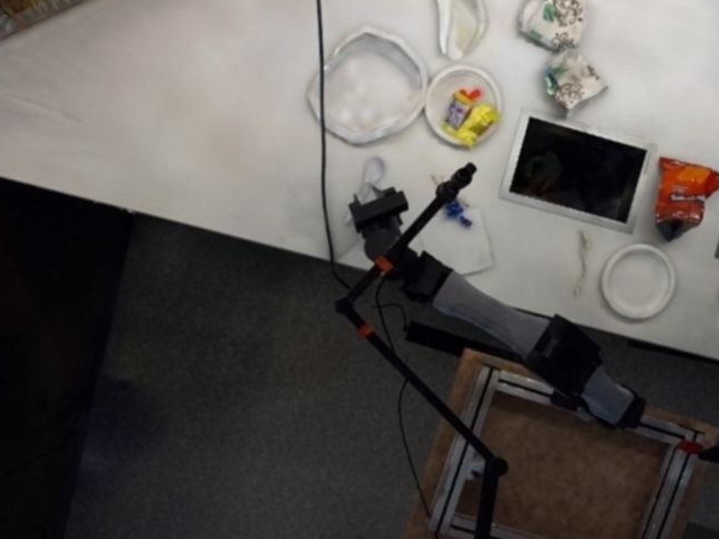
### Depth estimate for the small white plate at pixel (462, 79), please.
around 108.1 centimetres

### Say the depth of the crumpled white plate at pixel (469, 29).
around 108.7 centimetres

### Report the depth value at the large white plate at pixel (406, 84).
around 107.8 centimetres

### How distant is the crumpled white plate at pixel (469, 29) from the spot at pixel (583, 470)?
around 94.8 centimetres

